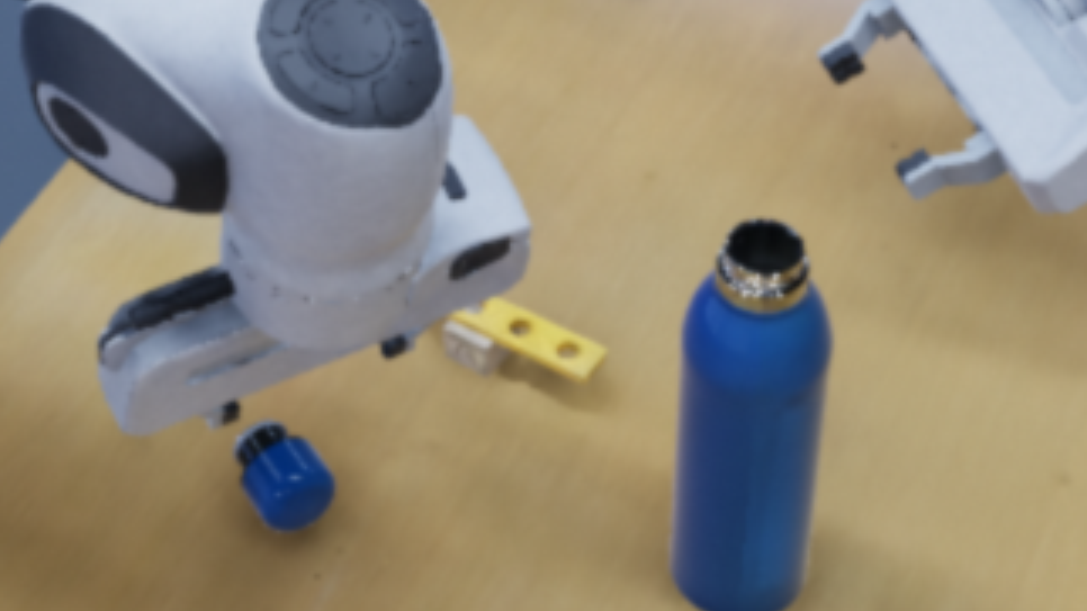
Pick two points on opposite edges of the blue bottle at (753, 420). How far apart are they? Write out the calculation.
Actual span: about 6.6 cm
Edges: (675, 416), (822, 424)
Span in the image = sqrt((822 - 675)^2 + (424 - 416)^2) = 147 px
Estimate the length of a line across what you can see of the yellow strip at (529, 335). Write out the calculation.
Actual span: about 7.4 cm
Edges: (479, 311), (597, 367)
Span in the image = sqrt((597 - 479)^2 + (367 - 311)^2) = 131 px
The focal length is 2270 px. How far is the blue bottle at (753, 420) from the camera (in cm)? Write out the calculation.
Distance from the camera = focal length * actual span / span in the image = 2270 * 6.6 / 147 = 101.9 cm
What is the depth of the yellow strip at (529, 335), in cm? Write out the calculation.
Distance from the camera = focal length * actual span / span in the image = 2270 * 7.4 / 131 = 128.2 cm
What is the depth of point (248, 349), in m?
0.990
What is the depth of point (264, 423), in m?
1.190
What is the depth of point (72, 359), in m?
1.283
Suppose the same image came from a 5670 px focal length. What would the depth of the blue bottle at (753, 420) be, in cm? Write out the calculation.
Distance from the camera = focal length * actual span / span in the image = 5670 * 6.6 / 147 = 254.6 cm
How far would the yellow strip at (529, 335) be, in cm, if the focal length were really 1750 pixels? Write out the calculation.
Distance from the camera = focal length * actual span / span in the image = 1750 * 7.4 / 131 = 98.9 cm
